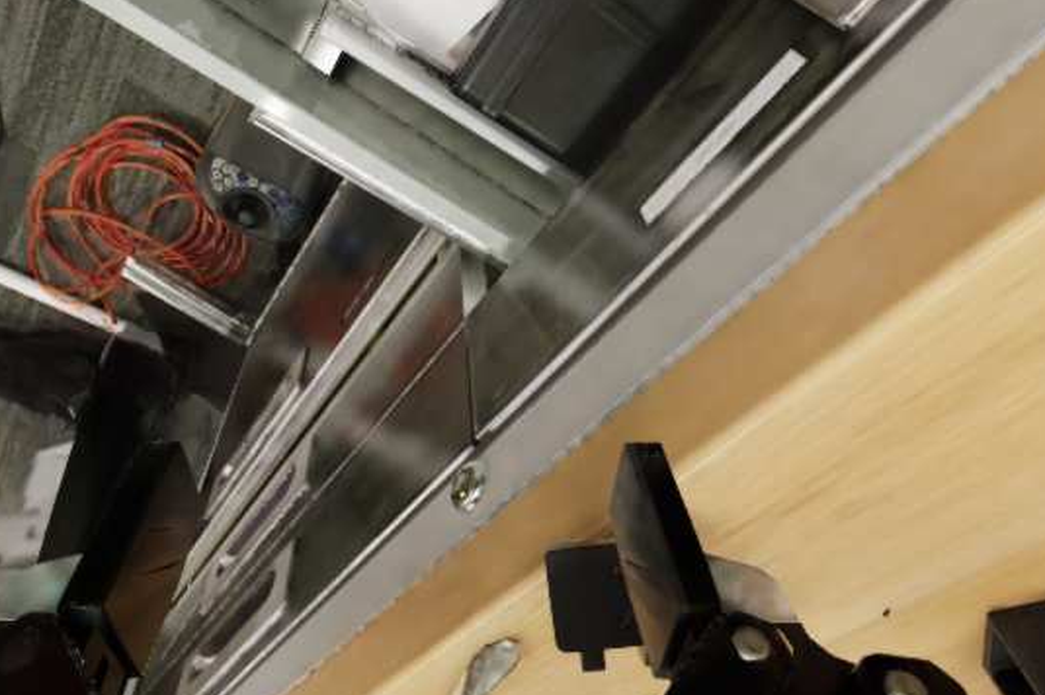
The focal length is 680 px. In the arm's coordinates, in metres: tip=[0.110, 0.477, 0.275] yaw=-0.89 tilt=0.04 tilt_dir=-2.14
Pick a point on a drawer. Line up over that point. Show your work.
Drawer: at (655, 192)
Spot straight below the gripper: (421, 80)
Offset right in the picture ≈ 0.086 m
Offset up in the picture ≈ -0.009 m
Picture right, in the arm's axes = (cos(yaw), sin(yaw)) = (cos(-0.89), sin(-0.89)) = (0.629, -0.777)
Picture up, in the arm's axes = (-sin(yaw), cos(yaw)) = (0.777, 0.629)
Move = offset right × picture right + offset up × picture up = 0.086 × (0.629, -0.777) + (-0.009) × (0.777, 0.629) = (0.047, -0.072) m
Target = tip + move = (0.110, 0.477) + (0.047, -0.072) = (0.157, 0.405) m
Length of the move = √(0.047² + (-0.072)²) = 0.086 m
Lined up already (within 0.02 m)? 0.086 ≥ 0.02, so no
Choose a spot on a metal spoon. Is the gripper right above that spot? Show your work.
Metal spoon: at (475, 678)
Spot straight below the gripper: (421, 80)
Offset right in the picture ≈ 0.019 m
Offset up in the picture ≈ -0.149 m
Picture right, in the arm's axes = (cos(yaw), sin(yaw)) = (cos(-0.89), sin(-0.89)) = (0.629, -0.777)
Picture up, in the arm's axes = (-sin(yaw), cos(yaw)) = (0.777, 0.629)
Move = offset right × picture right + offset up × picture up = 0.019 × (0.629, -0.777) + (-0.149) × (0.777, 0.629) = (-0.104, -0.108) m
Target = tip + move = (0.110, 0.477) + (-0.104, -0.108) = (0.006, 0.369) m
Length of the move = √((-0.104)² + (-0.108)²) = 0.150 m
Lined up (within 0.02 m)? 0.150 ≥ 0.02, so no
